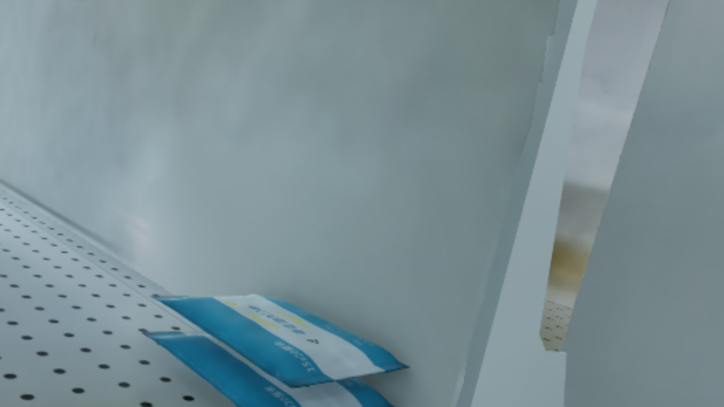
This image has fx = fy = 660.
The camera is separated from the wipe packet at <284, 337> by 330 mm.
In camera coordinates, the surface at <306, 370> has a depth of 302 mm.
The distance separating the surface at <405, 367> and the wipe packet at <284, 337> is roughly 65 mm.
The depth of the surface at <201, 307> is 350 mm.
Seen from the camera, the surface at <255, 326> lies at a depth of 337 mm.
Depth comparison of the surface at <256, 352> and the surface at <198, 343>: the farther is the surface at <198, 343>.
